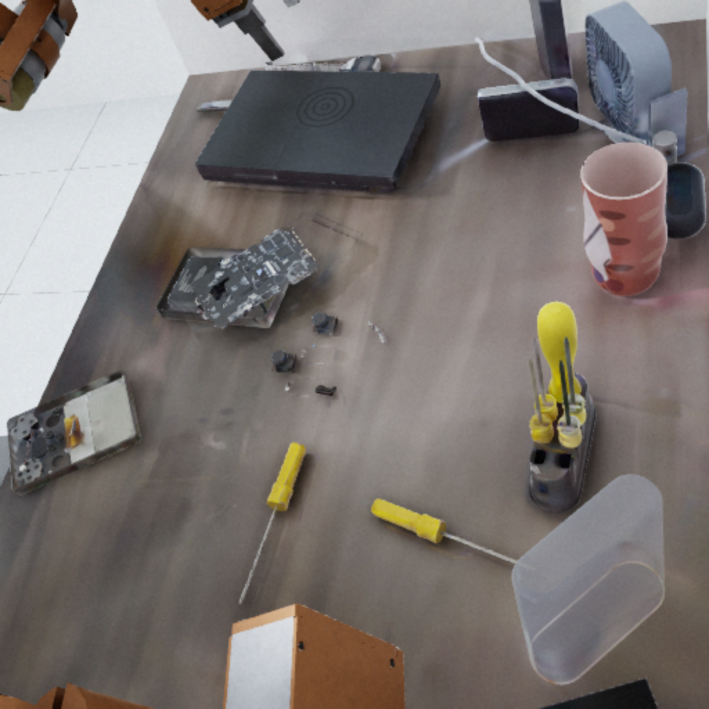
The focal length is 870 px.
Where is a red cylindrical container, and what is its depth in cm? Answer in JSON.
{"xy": [639, 200], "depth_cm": 63.6}
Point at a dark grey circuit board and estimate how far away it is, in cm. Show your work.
Location: (245, 270)
Edges: (201, 307), (303, 245)
Apparent size = sqrt((303 - 201)^2 + (307 - 245)^2) = 119 px
Real size: about 11.4 cm
Depth = focal length * real size / apparent size = 870 * 11.4 / 119 = 83.3 cm
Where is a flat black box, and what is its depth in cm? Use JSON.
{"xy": [288, 147], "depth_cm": 92.6}
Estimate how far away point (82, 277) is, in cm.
211.3
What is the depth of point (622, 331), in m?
0.717
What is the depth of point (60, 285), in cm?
211.6
